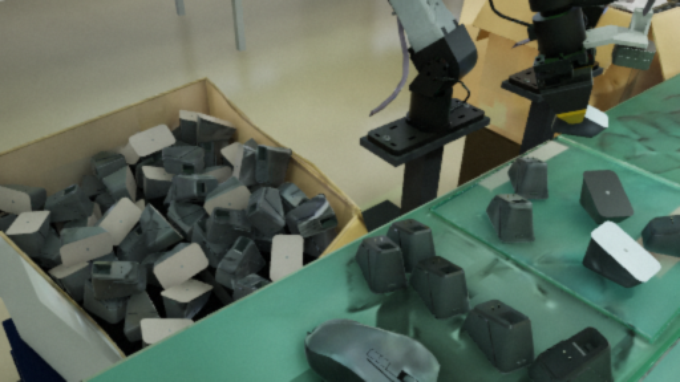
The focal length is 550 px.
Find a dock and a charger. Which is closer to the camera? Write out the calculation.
Dock: at (376, 271), depth ≈ 56.0 cm
Charger: at (136, 311), depth ≈ 70.3 cm
Comparison: 56.0 < 70.3
Closer: dock
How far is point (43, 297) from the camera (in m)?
0.776
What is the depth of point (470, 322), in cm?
51.7
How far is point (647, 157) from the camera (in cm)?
79.4
